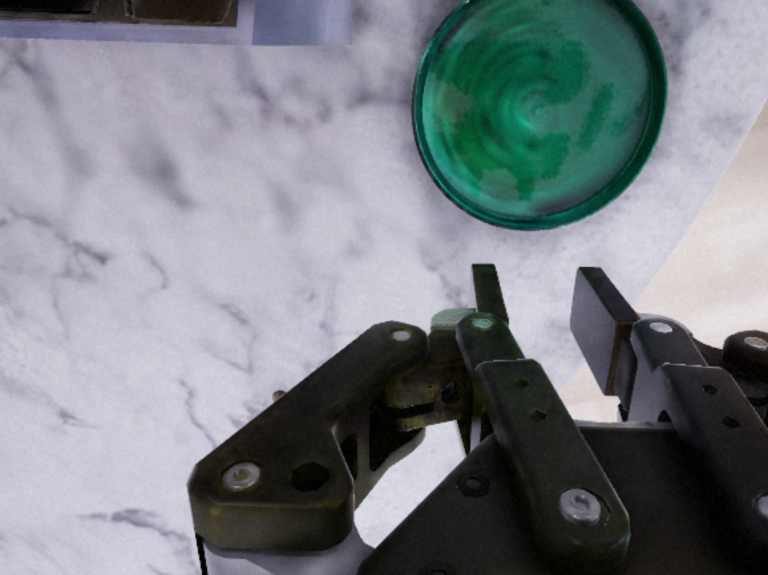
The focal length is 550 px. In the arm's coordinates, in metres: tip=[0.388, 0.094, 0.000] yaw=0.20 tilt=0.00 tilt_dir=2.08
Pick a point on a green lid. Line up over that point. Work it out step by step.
Green lid: pixel (528, 101)
Spot straight below the gripper: (507, 235)
Error right in the picture ~ 0.002 m
Error up in the picture ~ 0.053 m
Picture right, in the arm's axes = (cos(yaw), sin(yaw)) = (cos(0.20), sin(0.20)) = (0.980, 0.199)
Picture up, in the arm's axes = (-sin(yaw), cos(yaw)) = (-0.199, 0.980)
Move = error right * picture right + error up * picture up = 0.002 * (0.980, 0.199) + 0.053 * (-0.199, 0.980) = (-0.009, 0.052) m
Target = tip + move = (0.388, 0.094) + (-0.009, 0.052) = (0.379, 0.146) m
Distance to move = sqrt((-0.009)**2 + 0.052**2) = 0.053 m
Lined up to begin with (within 0.02 m)? 0.053 >= 0.02, so no
